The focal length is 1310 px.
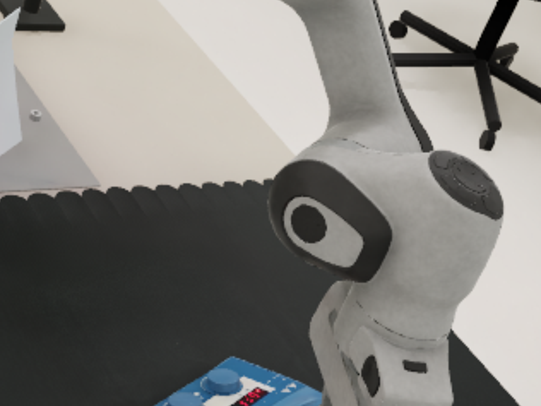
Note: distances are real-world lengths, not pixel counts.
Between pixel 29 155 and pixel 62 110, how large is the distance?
13.3cm

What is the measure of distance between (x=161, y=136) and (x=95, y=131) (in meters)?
0.095

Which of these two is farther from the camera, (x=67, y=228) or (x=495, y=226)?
(x=67, y=228)

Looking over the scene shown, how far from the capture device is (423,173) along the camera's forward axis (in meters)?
0.992

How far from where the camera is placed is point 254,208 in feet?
5.509

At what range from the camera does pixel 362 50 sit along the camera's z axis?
1.084 meters

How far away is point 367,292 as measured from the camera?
41.04 inches

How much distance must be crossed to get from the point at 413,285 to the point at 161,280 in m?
0.532

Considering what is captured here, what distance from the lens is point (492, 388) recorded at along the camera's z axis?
1.532m

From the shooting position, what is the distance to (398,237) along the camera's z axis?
39.62 inches

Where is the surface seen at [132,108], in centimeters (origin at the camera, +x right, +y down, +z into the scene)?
(-18.7, -12.8, 178.2)

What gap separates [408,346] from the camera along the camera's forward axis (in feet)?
3.416

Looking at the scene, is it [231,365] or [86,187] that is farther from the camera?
[86,187]

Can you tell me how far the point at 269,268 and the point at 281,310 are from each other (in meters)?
0.080

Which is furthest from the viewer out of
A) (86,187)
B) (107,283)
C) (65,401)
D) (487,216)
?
(86,187)

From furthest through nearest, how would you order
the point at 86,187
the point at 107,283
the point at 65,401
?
1. the point at 86,187
2. the point at 107,283
3. the point at 65,401

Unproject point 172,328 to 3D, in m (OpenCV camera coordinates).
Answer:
(-0.107, 0.136, 1.423)

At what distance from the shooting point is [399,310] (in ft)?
3.375

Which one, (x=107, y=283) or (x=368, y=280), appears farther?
(x=107, y=283)

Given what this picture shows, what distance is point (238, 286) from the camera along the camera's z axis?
152.7cm

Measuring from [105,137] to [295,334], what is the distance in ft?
1.302

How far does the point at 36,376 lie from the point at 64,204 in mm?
304

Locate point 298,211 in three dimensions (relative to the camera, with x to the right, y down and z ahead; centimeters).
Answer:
(2.2, 0.7, 102.3)
